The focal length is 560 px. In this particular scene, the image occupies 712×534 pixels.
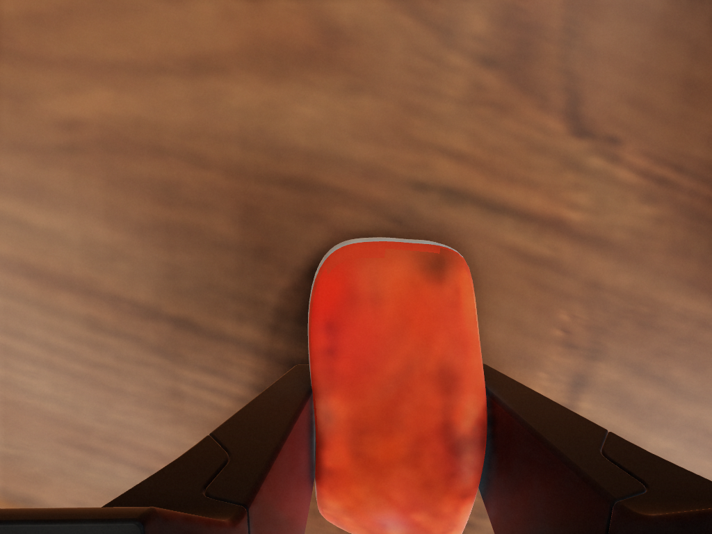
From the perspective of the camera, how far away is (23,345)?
0.12 metres

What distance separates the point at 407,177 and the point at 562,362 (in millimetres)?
53

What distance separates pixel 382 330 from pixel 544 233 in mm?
45

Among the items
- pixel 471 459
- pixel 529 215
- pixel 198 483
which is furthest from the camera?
pixel 529 215

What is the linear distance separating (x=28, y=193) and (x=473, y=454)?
0.10m

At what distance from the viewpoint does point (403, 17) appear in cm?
10.4

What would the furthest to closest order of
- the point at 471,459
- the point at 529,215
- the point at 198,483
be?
the point at 529,215
the point at 471,459
the point at 198,483

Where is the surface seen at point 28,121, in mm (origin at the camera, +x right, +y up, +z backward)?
(-62, 28, -106)

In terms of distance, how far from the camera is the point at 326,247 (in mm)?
113

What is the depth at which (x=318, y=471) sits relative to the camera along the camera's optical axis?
0.10 m

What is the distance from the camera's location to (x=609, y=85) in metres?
0.11

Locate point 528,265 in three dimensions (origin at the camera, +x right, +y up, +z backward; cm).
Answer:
(3.6, 0.0, -11.5)

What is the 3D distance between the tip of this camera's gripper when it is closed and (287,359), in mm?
22

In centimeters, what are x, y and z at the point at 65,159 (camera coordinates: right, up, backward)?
(-5.6, 2.1, -10.8)

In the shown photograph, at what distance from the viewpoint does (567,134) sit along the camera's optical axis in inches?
4.30

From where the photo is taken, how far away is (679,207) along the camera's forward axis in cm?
11.3

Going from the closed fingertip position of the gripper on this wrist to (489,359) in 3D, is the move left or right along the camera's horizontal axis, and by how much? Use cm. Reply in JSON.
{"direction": "right", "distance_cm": 2.4}

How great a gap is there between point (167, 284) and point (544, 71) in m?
0.09

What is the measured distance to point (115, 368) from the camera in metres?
0.12

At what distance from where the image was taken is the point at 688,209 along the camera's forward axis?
11.3 cm

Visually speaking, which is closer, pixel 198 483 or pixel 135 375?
pixel 198 483

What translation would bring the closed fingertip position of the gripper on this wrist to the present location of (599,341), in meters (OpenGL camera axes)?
(0.047, 0.009, -0.009)

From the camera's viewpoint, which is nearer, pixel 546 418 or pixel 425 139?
pixel 546 418

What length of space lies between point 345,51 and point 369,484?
78mm

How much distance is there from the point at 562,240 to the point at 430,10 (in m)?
0.05

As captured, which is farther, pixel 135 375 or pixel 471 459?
pixel 135 375

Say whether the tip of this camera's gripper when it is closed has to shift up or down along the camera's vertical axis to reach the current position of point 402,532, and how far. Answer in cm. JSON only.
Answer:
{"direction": "down", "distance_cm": 2.4}
